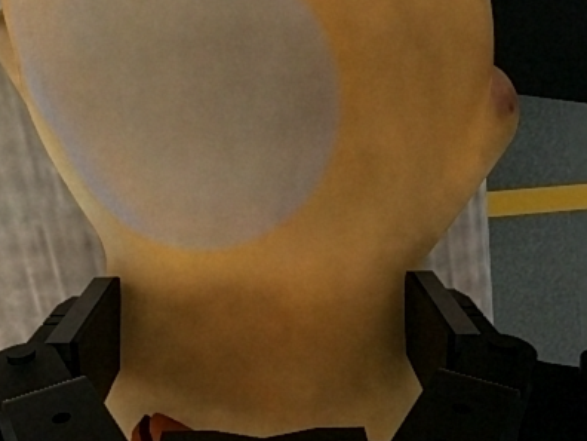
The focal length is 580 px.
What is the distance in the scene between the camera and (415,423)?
0.082 m

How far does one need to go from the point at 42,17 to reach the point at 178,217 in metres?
0.050

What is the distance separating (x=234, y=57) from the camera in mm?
105

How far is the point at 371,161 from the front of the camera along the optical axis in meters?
0.118

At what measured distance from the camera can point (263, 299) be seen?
0.439ft

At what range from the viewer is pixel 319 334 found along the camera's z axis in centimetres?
14.0

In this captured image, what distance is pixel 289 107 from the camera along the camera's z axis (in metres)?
0.109

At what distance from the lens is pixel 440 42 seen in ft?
0.384

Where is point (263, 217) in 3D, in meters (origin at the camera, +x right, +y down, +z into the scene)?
(-0.006, -0.001, 0.119)

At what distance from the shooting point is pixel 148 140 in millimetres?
112

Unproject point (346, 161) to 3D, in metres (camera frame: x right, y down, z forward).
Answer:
(0.011, -0.012, 0.116)

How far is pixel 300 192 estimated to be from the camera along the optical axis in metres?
0.117

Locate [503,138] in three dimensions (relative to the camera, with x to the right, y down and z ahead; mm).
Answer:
(55, -22, 152)
